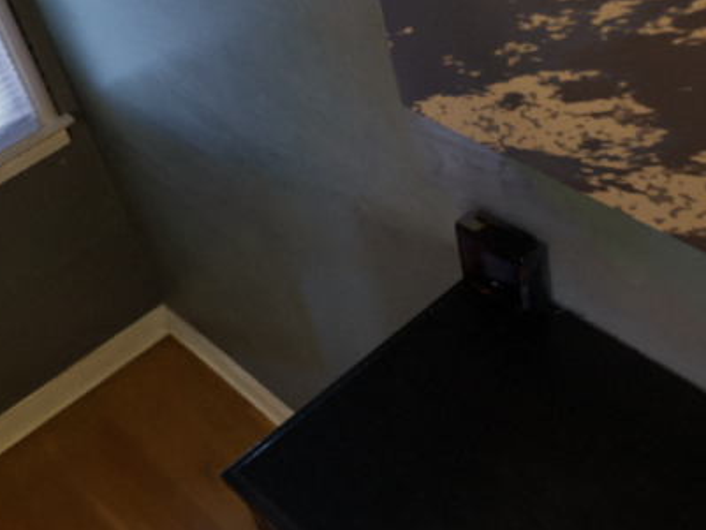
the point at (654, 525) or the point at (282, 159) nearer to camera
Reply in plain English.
The point at (654, 525).
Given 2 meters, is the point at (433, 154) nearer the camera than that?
Yep.
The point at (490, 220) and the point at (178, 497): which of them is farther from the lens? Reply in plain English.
the point at (178, 497)
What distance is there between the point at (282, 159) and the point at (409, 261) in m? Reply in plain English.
Close to 0.34 meters.
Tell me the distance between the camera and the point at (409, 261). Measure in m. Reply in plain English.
Looks like 1.86 meters.
